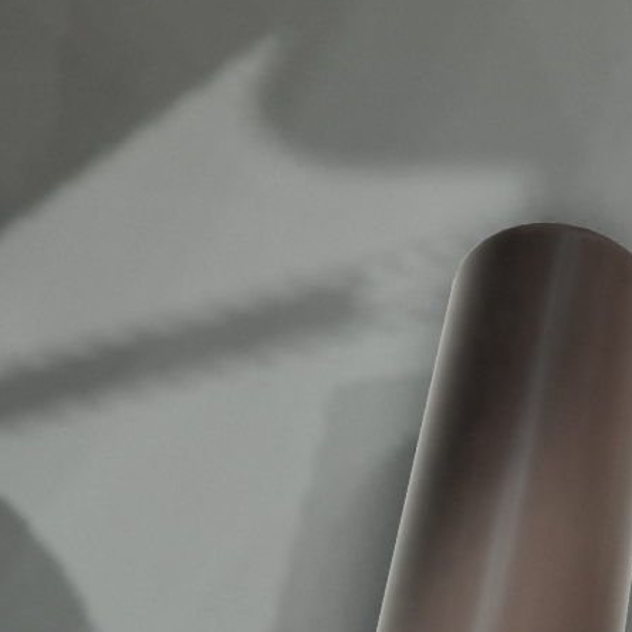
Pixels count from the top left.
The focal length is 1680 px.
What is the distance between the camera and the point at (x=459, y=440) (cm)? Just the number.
8.2
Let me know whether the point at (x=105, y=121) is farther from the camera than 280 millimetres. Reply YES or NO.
NO
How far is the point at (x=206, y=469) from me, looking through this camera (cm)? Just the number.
10.0
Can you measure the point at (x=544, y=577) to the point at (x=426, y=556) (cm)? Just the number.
0.6
